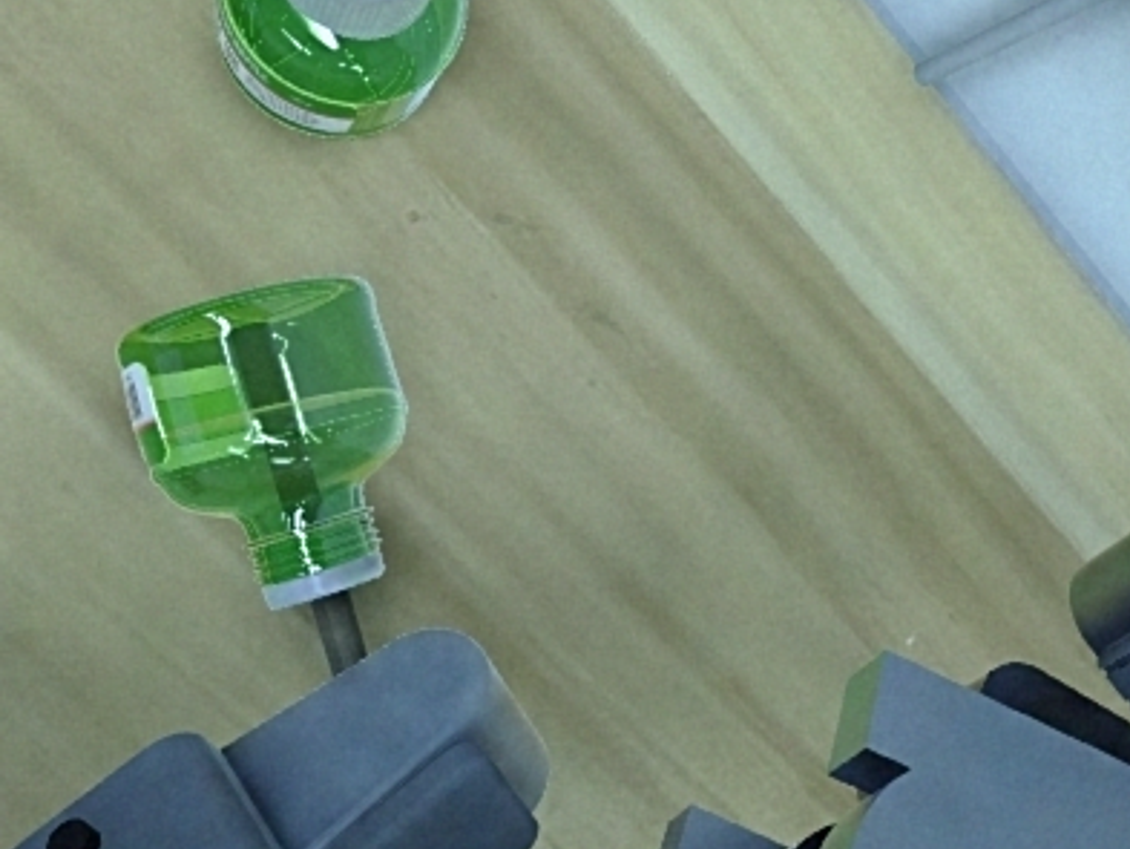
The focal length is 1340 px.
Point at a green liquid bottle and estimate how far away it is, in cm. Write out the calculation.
Position in the image: (251, 404)
Edge pixels: (191, 512), (396, 449)
Apparent size = √((396 - 191)² + (512 - 449)²) = 214 px
Physical size ≈ 3.6 cm
Distance = focal length × physical size / apparent size = 1340 × 3.6 / 214 = 22.5 cm
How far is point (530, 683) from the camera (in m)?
0.276
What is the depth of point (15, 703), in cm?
23.7
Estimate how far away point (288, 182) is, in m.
0.270
